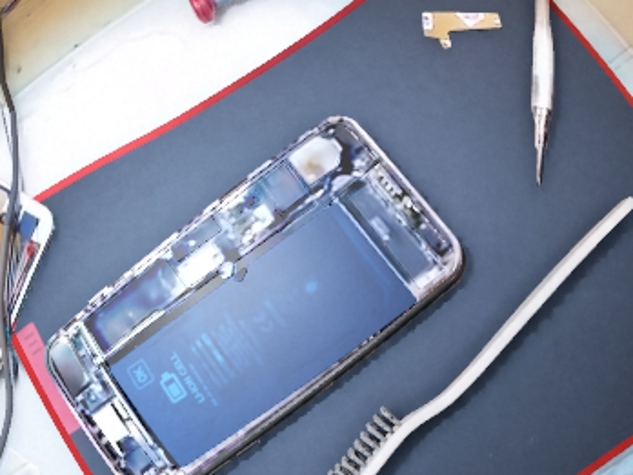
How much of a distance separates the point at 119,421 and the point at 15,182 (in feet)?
0.36

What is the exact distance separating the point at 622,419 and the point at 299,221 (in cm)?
15.0

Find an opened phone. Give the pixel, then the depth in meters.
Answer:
[222, 333], 0.177 meters

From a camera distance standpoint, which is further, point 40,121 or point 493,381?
point 40,121

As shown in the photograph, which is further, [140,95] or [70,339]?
[140,95]

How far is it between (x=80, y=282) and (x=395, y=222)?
12.6 cm

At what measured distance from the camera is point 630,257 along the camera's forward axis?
0.18 meters

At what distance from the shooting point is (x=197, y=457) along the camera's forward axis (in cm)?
17.0

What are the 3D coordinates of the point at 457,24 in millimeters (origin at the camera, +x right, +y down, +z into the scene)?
(59, -91, 198)

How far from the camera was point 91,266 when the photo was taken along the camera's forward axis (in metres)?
0.19

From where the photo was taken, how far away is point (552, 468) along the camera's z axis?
16.5cm

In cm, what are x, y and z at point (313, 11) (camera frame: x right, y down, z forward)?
(-0.2, -9.9, 20.8)

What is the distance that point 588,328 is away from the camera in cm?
17.4

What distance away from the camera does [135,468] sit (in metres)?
0.17

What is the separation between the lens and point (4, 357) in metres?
0.18

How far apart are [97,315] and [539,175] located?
0.585 feet

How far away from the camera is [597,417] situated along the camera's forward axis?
167 mm
